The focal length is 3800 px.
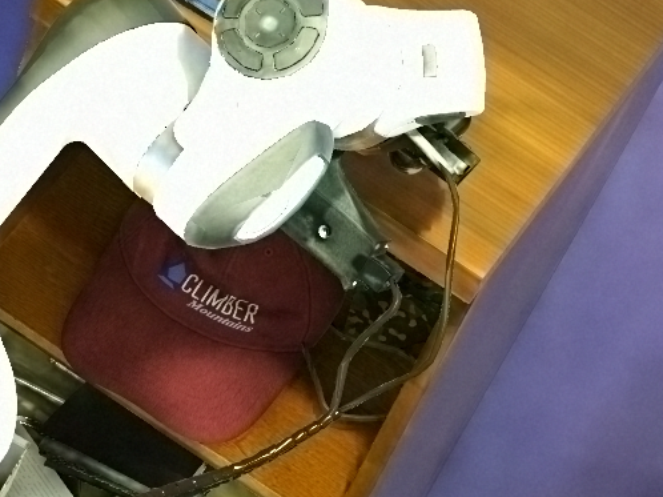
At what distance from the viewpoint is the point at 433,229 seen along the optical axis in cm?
257.6

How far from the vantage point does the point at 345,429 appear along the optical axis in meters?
2.927

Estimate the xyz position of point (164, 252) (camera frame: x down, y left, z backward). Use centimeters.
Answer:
(0.3, 12.8, -290.4)

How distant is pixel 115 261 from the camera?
2.933m

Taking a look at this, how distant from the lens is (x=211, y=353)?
2.892 meters

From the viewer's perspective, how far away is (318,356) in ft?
9.709

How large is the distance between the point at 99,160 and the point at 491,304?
1.308 feet

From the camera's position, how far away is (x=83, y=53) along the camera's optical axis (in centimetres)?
229.4

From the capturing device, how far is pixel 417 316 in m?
2.974

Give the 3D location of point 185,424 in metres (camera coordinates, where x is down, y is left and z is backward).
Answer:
(0.133, 0.110, -2.872)

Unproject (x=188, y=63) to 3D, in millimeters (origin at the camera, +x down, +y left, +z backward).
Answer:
(-112, 86, -2289)

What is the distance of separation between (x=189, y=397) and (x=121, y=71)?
63.3cm

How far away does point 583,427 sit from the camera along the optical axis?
328.7 cm

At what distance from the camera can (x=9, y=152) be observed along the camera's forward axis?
7.530 feet

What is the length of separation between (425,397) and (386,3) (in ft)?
0.945
